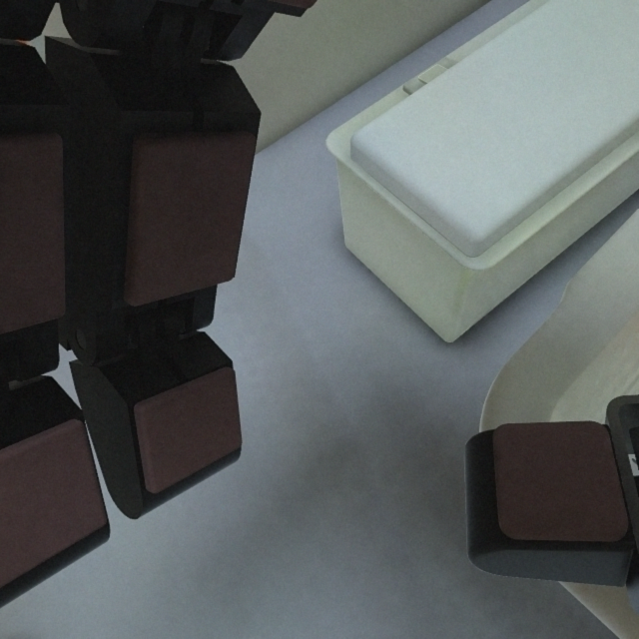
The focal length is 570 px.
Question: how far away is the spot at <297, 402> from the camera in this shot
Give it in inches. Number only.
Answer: 10.9

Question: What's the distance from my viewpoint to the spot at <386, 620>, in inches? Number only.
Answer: 9.0

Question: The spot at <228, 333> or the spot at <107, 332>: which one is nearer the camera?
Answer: spot at <107, 332>

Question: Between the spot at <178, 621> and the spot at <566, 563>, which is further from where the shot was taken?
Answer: spot at <178, 621>

